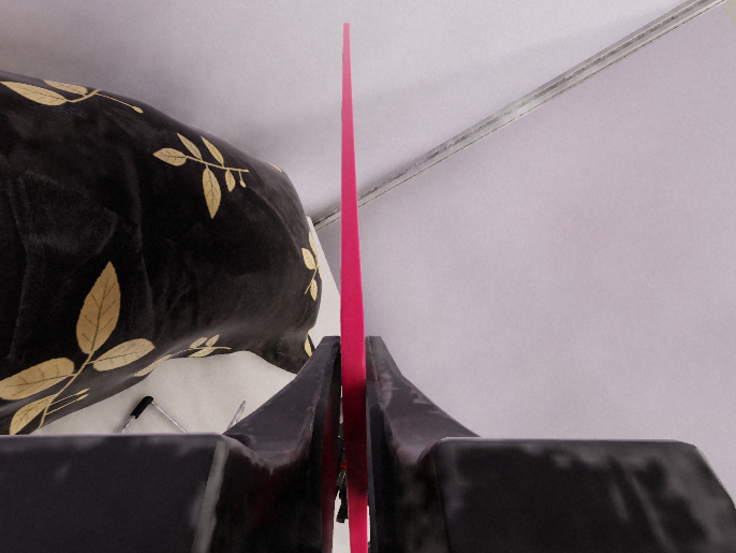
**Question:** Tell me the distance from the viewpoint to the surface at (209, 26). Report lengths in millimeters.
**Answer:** 539

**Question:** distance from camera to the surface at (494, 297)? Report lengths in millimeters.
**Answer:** 1075

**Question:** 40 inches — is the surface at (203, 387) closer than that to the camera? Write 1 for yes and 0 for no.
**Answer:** 1

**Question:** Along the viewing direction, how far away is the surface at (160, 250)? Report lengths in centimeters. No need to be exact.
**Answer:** 47

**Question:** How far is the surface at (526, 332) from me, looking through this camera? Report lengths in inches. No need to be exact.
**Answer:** 41

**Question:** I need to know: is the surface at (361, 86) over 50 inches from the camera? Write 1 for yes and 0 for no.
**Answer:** 0

